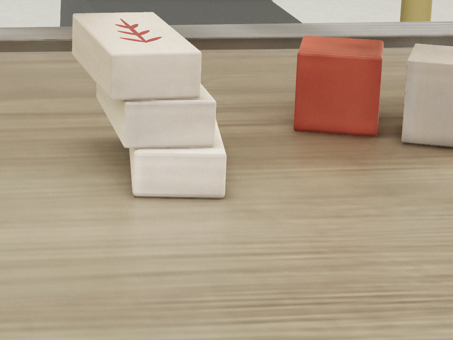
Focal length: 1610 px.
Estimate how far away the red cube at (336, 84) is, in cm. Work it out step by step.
Physical span ≈ 2.9 cm
Opposite edges: (295, 82), (380, 88)
Apparent span = √((380 − 295)² + (88 − 82)²) = 85 px
Depth = focal length × physical span / apparent span = 1610 × 2.9 / 85 = 54.9 cm
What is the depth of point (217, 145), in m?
0.479
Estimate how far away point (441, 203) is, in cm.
47.9
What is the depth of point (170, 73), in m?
0.471
